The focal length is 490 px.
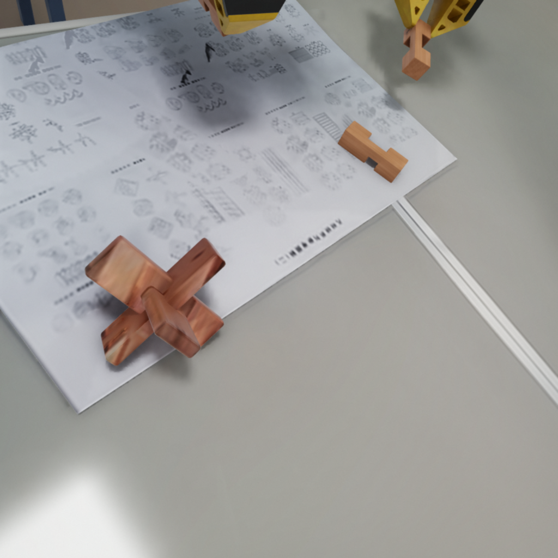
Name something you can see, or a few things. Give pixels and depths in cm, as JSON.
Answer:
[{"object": "wooden burr puzzle", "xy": [176, 315], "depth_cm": 27.2}]

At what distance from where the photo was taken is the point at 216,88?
0.441 meters

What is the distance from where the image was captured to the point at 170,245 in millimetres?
348

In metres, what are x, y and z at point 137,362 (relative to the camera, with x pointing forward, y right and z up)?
(0.301, -0.087, -0.051)

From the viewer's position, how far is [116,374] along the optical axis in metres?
0.294

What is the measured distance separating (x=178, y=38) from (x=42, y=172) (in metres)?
0.196

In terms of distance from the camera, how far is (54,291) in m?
0.307

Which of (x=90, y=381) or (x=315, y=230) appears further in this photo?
(x=315, y=230)

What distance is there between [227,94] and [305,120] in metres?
0.075

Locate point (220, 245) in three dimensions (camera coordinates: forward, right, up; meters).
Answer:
(0.361, -0.043, 0.025)

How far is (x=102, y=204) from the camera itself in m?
0.347

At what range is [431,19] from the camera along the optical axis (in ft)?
1.588

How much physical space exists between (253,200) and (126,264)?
0.150 m

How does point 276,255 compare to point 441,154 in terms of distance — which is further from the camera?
point 441,154

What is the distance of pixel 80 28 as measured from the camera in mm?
424

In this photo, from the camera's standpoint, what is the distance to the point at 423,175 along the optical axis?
0.471 metres

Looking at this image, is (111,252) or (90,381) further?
(90,381)

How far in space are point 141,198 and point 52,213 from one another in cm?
6.1
